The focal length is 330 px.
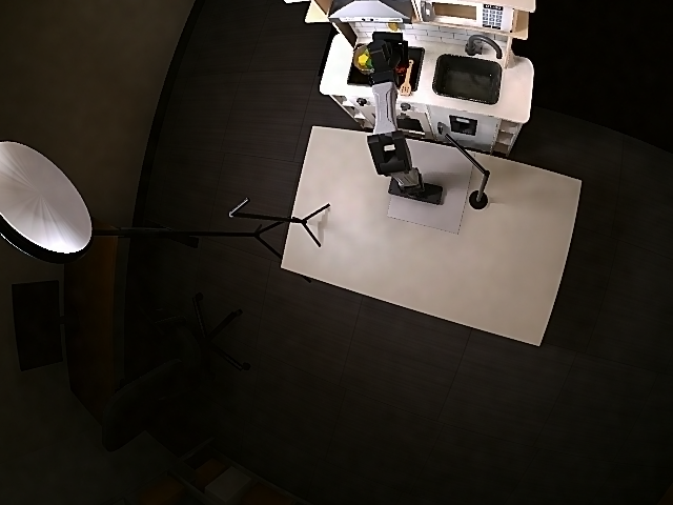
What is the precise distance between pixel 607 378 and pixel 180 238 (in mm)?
2848

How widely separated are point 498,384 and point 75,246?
182.8 cm

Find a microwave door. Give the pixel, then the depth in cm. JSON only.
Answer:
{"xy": [446, 14], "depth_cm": 73.6}

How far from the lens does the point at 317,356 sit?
1.88 meters

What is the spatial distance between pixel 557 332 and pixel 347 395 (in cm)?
121.1

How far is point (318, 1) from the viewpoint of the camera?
0.84 m

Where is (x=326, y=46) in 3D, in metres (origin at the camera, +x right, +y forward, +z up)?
(-0.062, 1.782, 1.272)

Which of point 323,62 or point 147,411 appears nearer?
point 147,411

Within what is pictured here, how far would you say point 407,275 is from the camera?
4.056 feet

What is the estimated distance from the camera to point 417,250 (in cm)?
121.8

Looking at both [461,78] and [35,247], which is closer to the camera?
[35,247]

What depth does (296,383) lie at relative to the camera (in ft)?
6.36

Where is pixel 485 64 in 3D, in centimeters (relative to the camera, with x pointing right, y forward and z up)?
(53.7, 98.1, 67.7)

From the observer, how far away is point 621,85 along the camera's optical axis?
114.9 centimetres

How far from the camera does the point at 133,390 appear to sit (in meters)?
1.14

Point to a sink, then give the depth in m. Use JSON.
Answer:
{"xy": [469, 71], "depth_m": 1.044}

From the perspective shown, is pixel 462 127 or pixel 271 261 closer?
pixel 462 127

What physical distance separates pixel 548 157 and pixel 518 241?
652mm

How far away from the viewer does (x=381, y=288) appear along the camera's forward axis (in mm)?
1277
